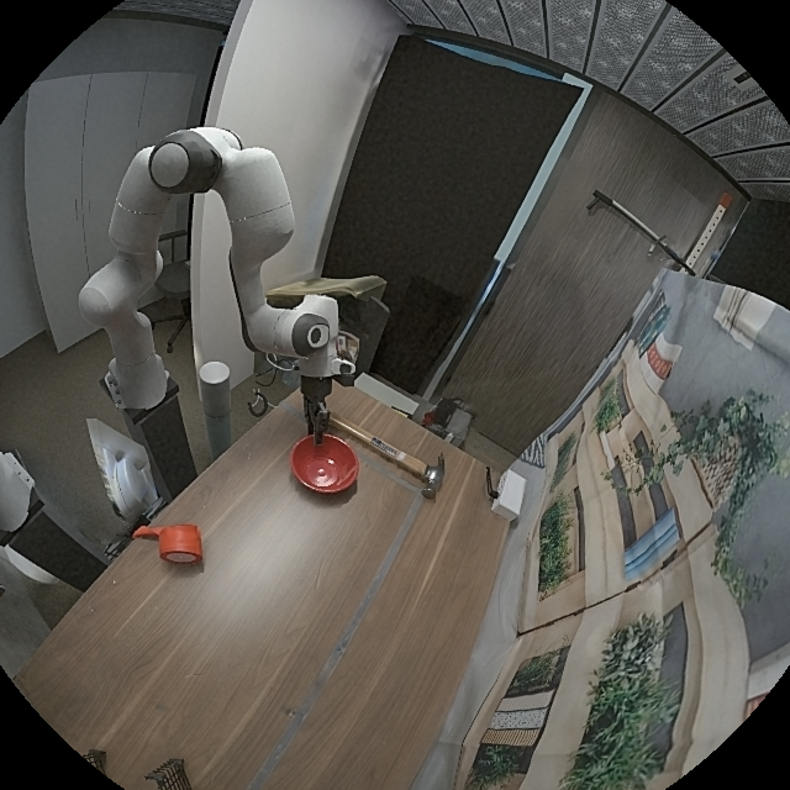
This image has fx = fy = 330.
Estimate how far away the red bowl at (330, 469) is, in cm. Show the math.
Actual size ≈ 16.4 cm
Edges: (290, 462), (359, 462)
Size in pixels = 359 − 290 = 69 px
Distance = focal length × actual size ÷ size in pixels = 330 × 16.4 ÷ 69 = 78.4 cm
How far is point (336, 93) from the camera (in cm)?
114.5
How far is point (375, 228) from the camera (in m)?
1.864
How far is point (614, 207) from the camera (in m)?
1.247
